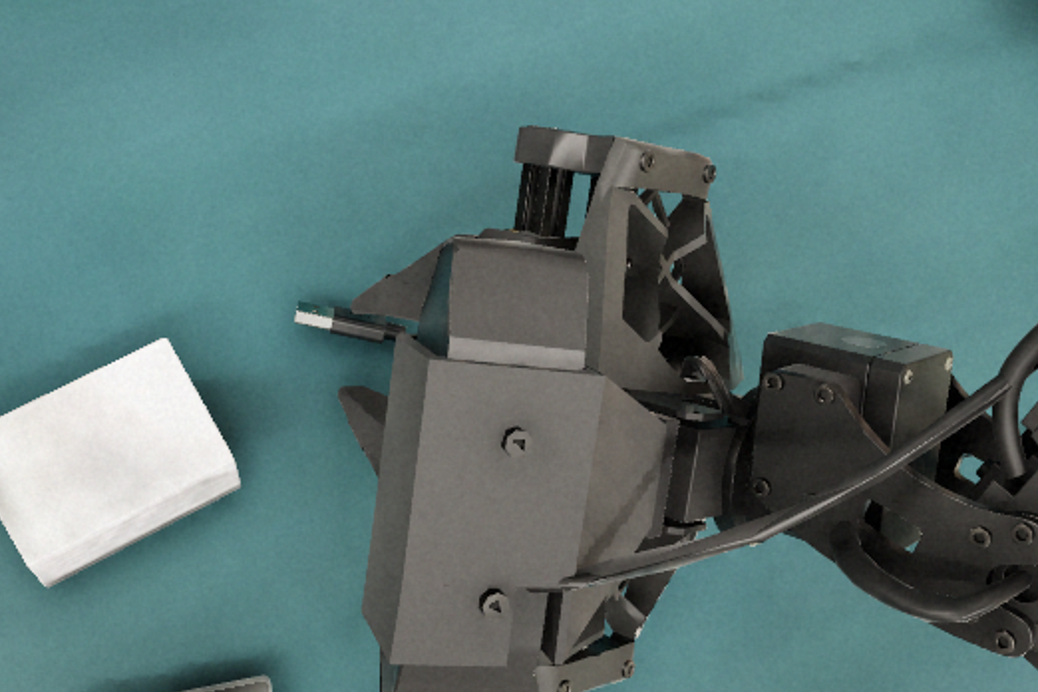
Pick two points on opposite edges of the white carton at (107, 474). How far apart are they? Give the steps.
True size ≈ 5.2 cm
Opposite edges: (61, 386), (141, 538)
Apparent size = √((141 − 61)² + (538 − 386)²) = 172 px
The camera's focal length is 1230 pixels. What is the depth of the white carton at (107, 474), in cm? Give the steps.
Depth = focal length × true size ÷ apparent size = 1230 × 5.2 ÷ 172 = 37.2 cm
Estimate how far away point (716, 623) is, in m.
0.40
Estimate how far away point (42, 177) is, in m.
0.43
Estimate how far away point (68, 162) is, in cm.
43.2
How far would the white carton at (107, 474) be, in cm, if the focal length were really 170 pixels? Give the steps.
Depth = focal length × true size ÷ apparent size = 170 × 5.2 ÷ 172 = 5.1 cm
